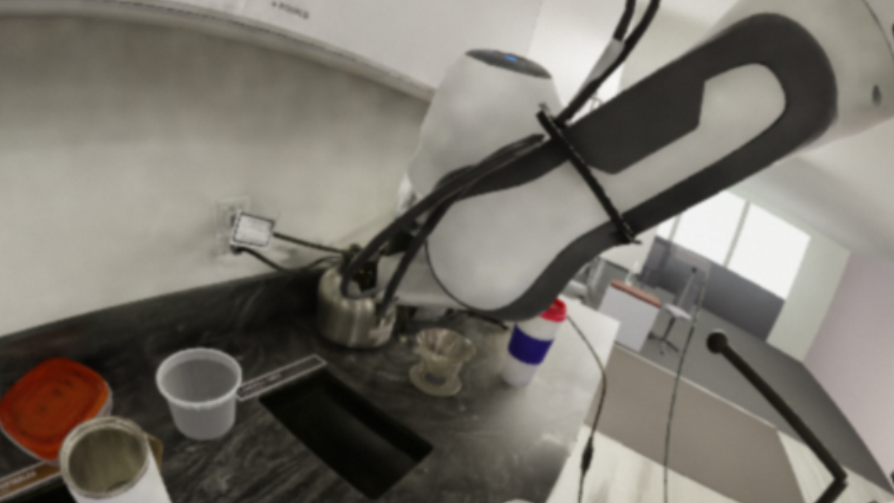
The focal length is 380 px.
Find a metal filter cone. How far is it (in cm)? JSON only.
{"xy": [433, 346], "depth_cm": 68.9}
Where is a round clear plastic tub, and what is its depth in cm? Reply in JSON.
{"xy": [205, 399], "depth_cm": 45.8}
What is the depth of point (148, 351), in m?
0.481
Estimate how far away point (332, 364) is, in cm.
64.1
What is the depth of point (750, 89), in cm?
9.6
